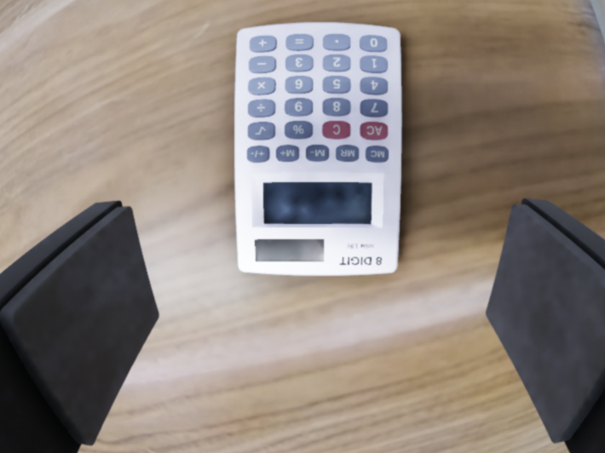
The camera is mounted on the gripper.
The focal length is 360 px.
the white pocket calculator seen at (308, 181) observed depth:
11.5 cm
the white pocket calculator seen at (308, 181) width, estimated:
5.4 cm
